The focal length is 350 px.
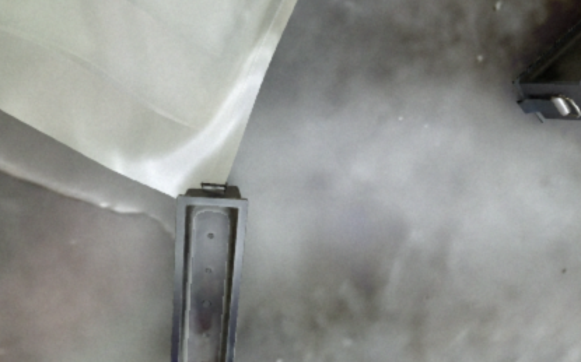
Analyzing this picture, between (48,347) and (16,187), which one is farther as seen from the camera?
(48,347)

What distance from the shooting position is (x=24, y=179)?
176 millimetres

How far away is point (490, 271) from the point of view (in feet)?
0.789

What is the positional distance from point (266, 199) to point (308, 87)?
0.066 meters

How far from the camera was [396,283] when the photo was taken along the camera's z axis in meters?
0.232

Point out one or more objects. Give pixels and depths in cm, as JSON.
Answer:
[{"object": "dark rectangular metal tray", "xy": [216, 287], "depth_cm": 18.2}, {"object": "narrow rectangular tray", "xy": [566, 76], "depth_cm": 18.2}]

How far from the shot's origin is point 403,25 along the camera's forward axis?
188 millimetres

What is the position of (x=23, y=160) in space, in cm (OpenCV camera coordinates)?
(-14.4, -1.1, 17.3)

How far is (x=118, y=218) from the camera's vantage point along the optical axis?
191 mm

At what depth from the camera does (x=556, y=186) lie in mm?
230

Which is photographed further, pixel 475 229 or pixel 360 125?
pixel 475 229

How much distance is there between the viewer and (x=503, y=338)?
258mm

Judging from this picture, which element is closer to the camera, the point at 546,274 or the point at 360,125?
the point at 360,125

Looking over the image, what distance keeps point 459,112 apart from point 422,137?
0.024m

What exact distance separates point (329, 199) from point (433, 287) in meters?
0.093

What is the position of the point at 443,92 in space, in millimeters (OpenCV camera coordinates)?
(81, -48, 201)

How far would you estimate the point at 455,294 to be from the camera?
0.792 feet

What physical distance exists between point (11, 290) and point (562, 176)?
0.333 metres
